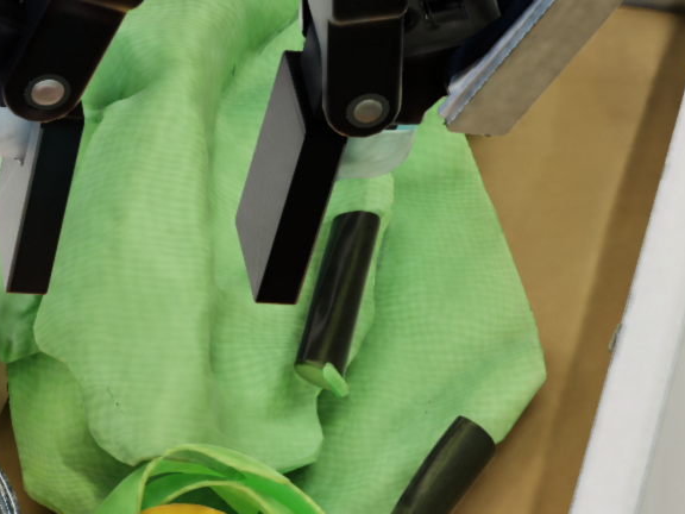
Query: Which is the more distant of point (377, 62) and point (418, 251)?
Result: point (418, 251)
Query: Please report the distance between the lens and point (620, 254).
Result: 78.0 cm, roughly.
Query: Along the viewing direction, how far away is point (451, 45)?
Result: 50.3 cm from the camera.
